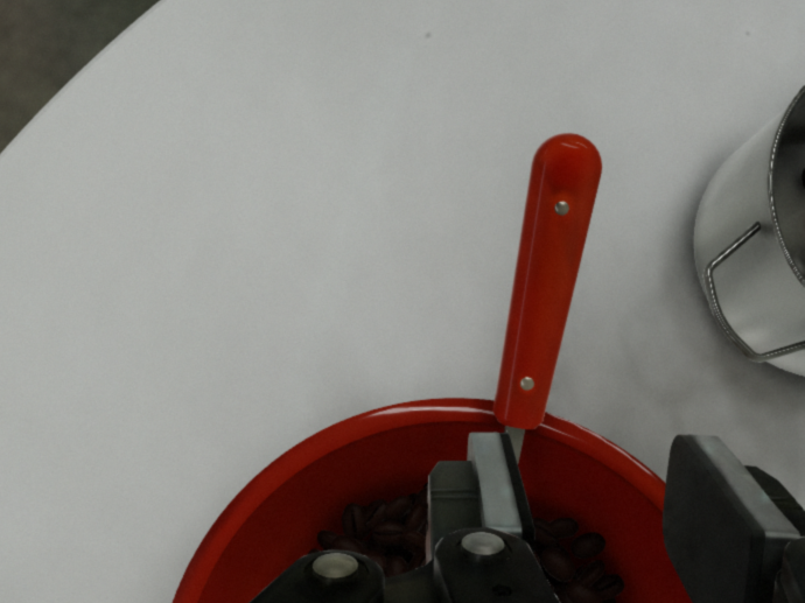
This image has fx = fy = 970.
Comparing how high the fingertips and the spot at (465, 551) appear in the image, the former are higher.
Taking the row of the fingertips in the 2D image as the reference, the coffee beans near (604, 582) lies below it.
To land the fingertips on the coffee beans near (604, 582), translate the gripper 3.1 centimetres to the right, 8.4 centimetres down and 10.6 centimetres forward.
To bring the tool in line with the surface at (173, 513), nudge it left.
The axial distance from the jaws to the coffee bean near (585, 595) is 10.2 centimetres.
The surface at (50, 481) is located 21.2 centimetres from the end effector's fingertips.
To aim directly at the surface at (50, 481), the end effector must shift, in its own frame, down.
